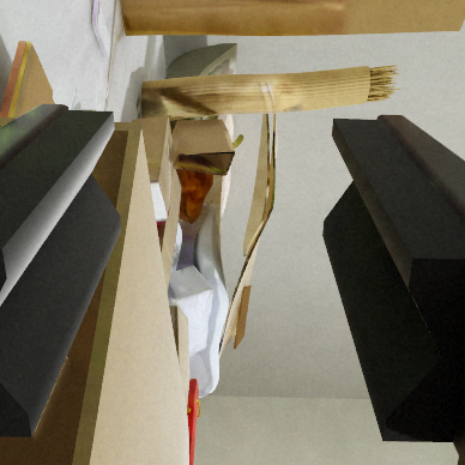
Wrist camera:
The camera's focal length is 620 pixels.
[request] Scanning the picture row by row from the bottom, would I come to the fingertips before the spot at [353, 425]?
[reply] no
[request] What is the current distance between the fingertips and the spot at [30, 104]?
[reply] 17.3 centimeters
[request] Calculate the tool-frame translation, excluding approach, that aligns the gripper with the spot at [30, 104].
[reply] left 8.2 centimeters, down 2.0 centimeters
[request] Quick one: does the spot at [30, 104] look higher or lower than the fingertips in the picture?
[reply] higher
